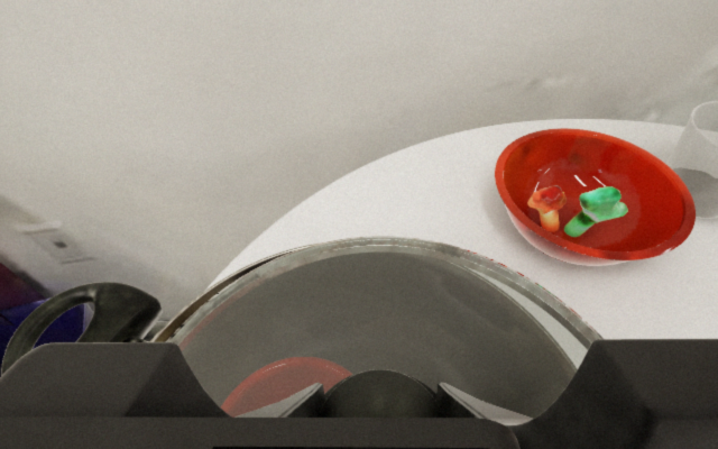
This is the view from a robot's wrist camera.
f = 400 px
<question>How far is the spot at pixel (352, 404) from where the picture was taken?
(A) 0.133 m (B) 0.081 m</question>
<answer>(A)</answer>
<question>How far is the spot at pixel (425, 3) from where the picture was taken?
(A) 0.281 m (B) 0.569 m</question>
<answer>(B)</answer>
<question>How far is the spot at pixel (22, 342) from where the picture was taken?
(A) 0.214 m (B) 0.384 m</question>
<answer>(A)</answer>
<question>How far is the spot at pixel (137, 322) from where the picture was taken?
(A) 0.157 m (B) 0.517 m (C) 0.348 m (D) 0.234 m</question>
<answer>(D)</answer>
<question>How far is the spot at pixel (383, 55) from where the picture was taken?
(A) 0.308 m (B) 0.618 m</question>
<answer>(B)</answer>
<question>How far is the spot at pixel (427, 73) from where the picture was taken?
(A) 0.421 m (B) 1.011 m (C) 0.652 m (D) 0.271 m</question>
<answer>(C)</answer>
